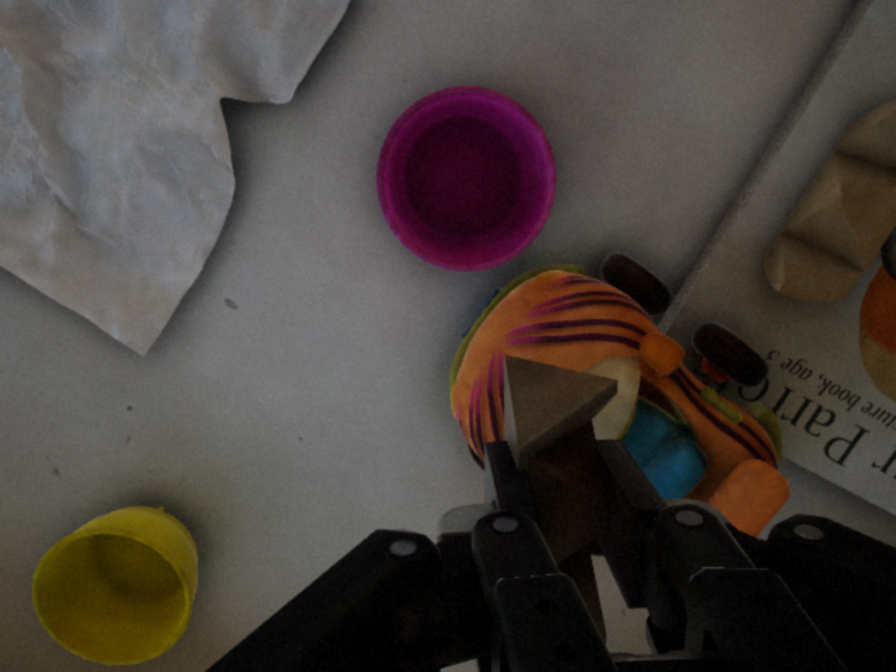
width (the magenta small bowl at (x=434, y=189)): 2.3 in
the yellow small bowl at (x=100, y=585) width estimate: 2.4 in
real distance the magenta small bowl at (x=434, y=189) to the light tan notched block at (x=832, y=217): 5.6 in
